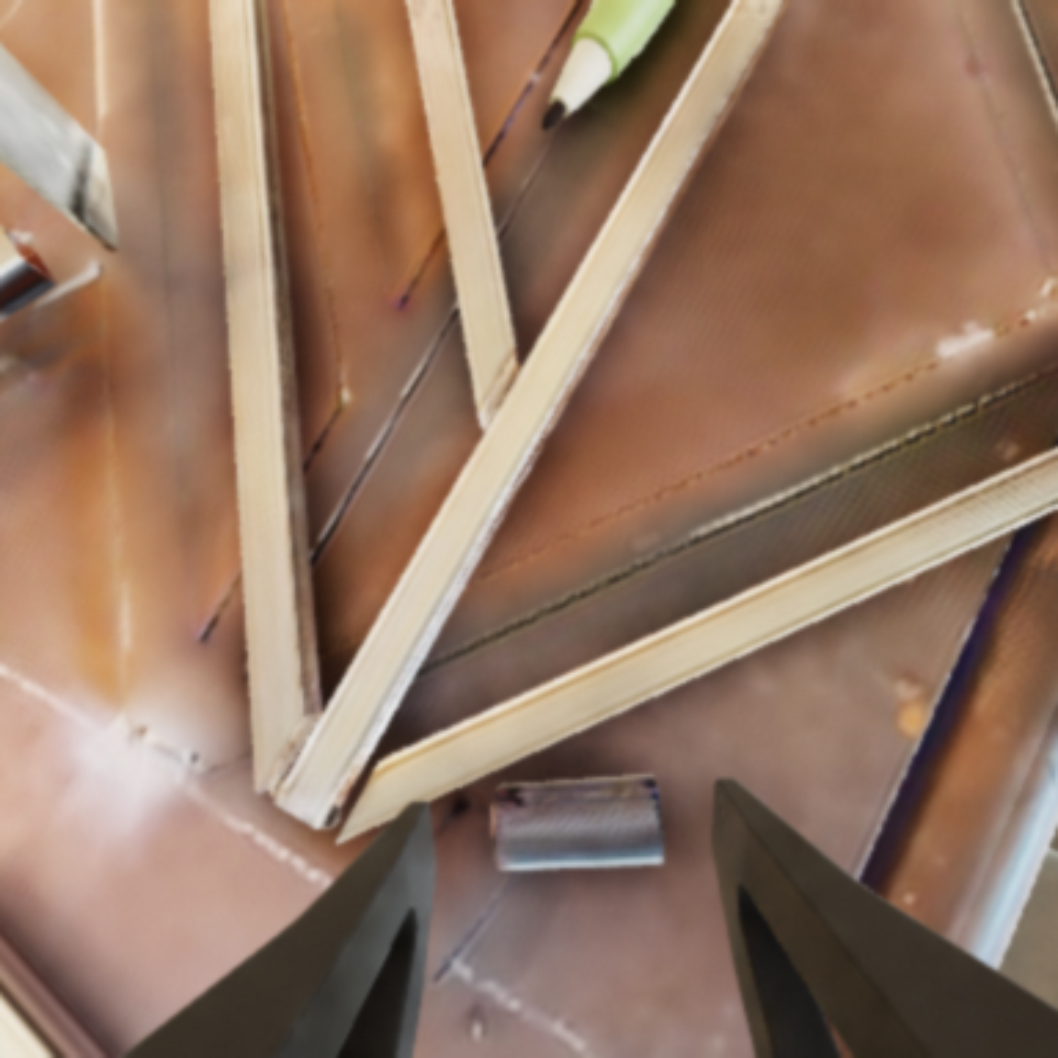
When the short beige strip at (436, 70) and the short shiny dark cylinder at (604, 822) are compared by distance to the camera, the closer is the short shiny dark cylinder.
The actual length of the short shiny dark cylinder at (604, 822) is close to 3.5 centimeters.
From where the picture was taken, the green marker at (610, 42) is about 17.3 centimeters away.
